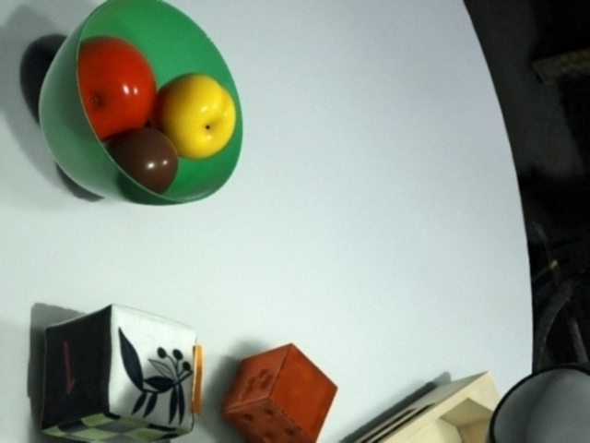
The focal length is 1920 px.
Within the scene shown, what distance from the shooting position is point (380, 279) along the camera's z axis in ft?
5.205

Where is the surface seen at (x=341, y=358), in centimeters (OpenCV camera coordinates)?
(3.7, 10.9, 152.6)

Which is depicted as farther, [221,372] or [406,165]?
[406,165]

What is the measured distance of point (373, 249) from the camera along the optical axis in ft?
5.220

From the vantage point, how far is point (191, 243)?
1.444 metres

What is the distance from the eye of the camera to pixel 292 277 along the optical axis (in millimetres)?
1512

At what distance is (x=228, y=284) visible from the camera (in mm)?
1459

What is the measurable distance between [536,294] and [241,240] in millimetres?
1413

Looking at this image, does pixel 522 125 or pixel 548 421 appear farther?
pixel 522 125

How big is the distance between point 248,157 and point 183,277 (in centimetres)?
13.4

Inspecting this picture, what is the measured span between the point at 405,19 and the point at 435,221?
0.611ft

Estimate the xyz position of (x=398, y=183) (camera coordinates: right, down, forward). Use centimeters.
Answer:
(8.8, -3.3, 163.8)

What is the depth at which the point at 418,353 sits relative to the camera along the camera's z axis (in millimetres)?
1595

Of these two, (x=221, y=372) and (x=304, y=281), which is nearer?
(x=221, y=372)

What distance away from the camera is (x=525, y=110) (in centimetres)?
310.5

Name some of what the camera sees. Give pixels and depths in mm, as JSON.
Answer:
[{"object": "yellow toy peach", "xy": [186, 121], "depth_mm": 1349}, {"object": "small orange-red block", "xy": [277, 401], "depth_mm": 1386}]

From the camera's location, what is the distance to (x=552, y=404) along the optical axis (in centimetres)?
101.2

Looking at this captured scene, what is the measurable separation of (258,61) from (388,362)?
26.6 cm
